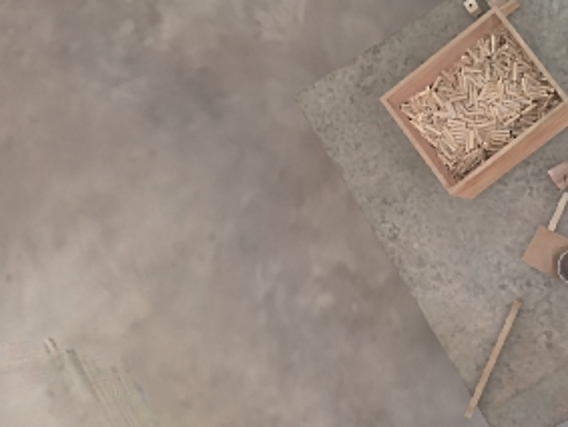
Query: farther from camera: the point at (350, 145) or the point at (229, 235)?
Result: Farther: the point at (229, 235)
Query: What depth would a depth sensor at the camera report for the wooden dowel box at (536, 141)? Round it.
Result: Close to 2.3m.
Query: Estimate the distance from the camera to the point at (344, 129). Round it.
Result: Approximately 2.6m.
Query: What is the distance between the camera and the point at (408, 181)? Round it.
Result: Estimated at 2.5m.
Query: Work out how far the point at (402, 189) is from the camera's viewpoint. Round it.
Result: The point at (402, 189) sits about 2.5m away.
